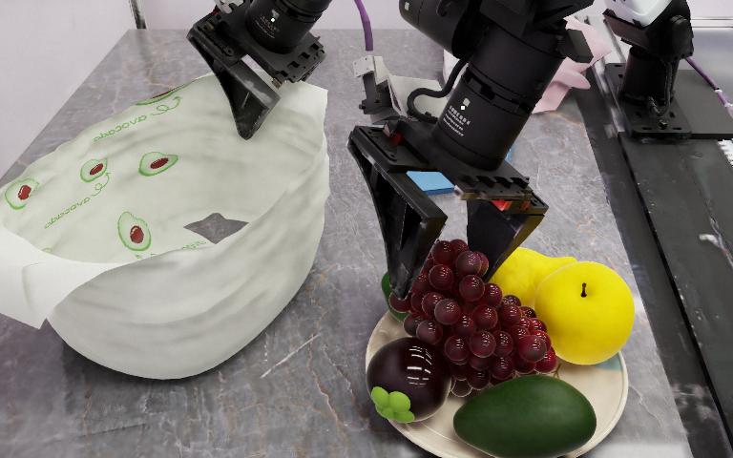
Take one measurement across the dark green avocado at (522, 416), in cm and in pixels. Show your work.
Actual size ≈ 10.0 cm
Edges: (453, 416), (596, 416)
Size in pixels = 596 - 453 = 143 px
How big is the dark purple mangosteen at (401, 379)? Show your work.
Actual size ≈ 6.3 cm
Edges: (365, 379), (451, 379)
Size in pixels = 451 - 365 = 86 px
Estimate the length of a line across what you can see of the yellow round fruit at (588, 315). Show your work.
Actual size ≈ 7.9 cm
Edges: (564, 267), (610, 357)
Size in pixels = sqrt((610 - 564)^2 + (357 - 267)^2) = 101 px
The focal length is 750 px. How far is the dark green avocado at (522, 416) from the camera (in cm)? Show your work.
Distance from the camera = focal length * actual size / size in pixels = 750 * 10.0 / 143 = 52.4 cm
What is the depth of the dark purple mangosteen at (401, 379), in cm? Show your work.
Distance from the camera = focal length * actual size / size in pixels = 750 * 6.3 / 86 = 54.9 cm
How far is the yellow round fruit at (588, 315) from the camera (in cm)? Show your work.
Distance from the camera = focal length * actual size / size in pixels = 750 * 7.9 / 101 = 58.7 cm
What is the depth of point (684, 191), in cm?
82.3
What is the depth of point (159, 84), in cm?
108.0
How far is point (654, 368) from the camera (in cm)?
62.2
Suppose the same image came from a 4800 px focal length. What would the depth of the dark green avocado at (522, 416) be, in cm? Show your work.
Distance from the camera = focal length * actual size / size in pixels = 4800 * 10.0 / 143 = 335.7 cm
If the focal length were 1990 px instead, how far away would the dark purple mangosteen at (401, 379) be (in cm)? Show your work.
Distance from the camera = focal length * actual size / size in pixels = 1990 * 6.3 / 86 = 145.8 cm
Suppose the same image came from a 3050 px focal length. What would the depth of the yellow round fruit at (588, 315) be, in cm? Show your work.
Distance from the camera = focal length * actual size / size in pixels = 3050 * 7.9 / 101 = 238.6 cm
